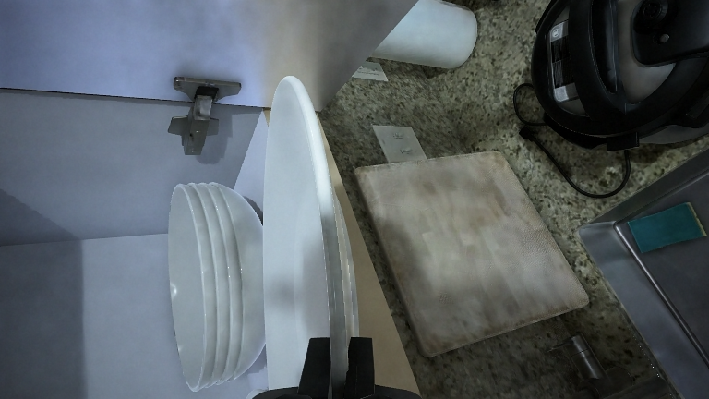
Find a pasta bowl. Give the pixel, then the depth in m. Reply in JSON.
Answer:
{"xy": [201, 329], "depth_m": 0.521}

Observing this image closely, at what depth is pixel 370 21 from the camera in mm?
354

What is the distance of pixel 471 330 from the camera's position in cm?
72.3

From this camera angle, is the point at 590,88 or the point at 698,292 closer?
the point at 590,88

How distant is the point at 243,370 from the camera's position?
422 millimetres

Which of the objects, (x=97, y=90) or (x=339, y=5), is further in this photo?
(x=97, y=90)

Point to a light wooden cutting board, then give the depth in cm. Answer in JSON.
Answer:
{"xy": [444, 211], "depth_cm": 84.8}

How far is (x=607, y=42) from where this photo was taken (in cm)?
53.3

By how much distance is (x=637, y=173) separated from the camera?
2.448ft

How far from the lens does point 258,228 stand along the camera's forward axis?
1.395ft

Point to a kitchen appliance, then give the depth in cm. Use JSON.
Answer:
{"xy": [687, 125], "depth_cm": 52.0}

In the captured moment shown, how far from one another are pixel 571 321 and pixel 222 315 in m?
0.756

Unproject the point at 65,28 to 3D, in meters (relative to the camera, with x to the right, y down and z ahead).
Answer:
(-0.203, -0.120, 0.298)

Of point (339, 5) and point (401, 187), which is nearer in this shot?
point (339, 5)

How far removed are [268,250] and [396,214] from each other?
53.0cm

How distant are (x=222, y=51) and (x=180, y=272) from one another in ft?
1.032

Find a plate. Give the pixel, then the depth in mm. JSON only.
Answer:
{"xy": [304, 207], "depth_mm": 230}

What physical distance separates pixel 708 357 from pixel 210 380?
89.7 cm

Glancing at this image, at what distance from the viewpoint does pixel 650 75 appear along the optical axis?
51.1 centimetres

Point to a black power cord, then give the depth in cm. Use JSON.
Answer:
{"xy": [525, 132], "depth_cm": 91.5}

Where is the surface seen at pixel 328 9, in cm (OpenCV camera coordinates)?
(-2.0, -14.7, 33.0)

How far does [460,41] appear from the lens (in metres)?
1.021
